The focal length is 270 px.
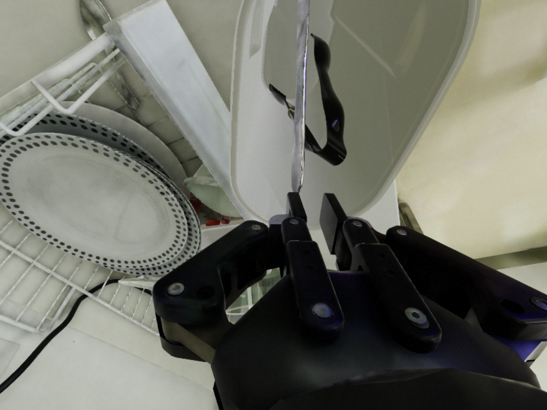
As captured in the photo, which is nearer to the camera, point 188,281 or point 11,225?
point 188,281

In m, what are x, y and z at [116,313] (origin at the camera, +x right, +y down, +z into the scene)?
(-0.358, 0.246, 0.580)

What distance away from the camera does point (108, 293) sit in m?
0.574

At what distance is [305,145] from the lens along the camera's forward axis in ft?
0.746

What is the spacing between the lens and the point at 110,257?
44.7cm

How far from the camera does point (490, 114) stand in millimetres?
1265

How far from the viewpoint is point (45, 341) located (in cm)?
39.5

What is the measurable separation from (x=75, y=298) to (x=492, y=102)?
1638mm

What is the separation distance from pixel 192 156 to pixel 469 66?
1243mm

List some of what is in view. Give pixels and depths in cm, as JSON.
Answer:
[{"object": "black power cord", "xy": [10, 380], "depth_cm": 33.4}, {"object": "black utensil", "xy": [331, 152], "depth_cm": 20.4}, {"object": "table knife", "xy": [301, 90], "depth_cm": 22.1}]

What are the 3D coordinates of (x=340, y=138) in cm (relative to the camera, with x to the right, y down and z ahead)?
(5.1, -5.2, 21.4)

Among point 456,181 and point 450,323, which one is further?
point 456,181

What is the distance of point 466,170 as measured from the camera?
4.860 ft

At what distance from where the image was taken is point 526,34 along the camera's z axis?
1045 millimetres

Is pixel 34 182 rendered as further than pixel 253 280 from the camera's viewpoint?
Yes

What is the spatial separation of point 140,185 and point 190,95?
0.174 metres

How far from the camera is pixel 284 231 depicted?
120 mm

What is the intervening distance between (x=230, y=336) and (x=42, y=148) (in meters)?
0.362
